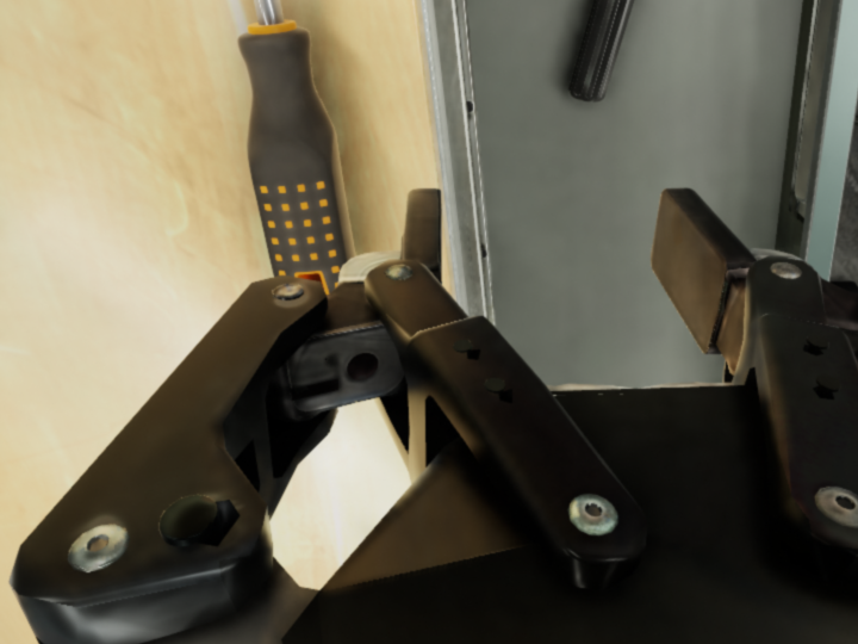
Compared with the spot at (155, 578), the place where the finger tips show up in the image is higher.
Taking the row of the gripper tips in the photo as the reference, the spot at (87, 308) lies below it.
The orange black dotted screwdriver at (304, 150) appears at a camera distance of 211 mm.
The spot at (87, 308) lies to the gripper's left.
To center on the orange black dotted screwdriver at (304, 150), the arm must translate left.
